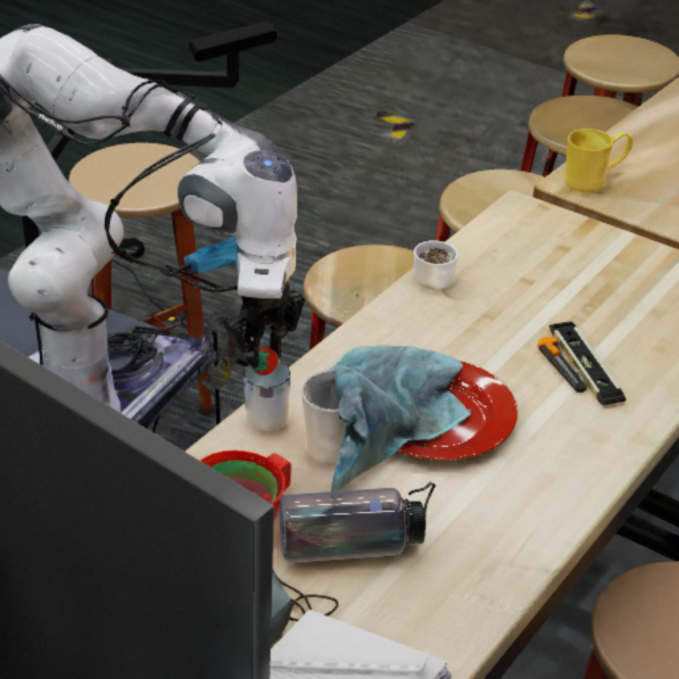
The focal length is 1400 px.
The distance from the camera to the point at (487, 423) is two hundred twenty-four centimetres.
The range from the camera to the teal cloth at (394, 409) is two hundred sixteen centimetres.
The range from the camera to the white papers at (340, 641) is one hundred eighty-one centimetres.
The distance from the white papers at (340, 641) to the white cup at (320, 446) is thirty-nine centimetres.
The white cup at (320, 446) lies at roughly two hundred thirteen centimetres from the camera.
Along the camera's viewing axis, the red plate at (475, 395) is two hundred thirty centimetres out.
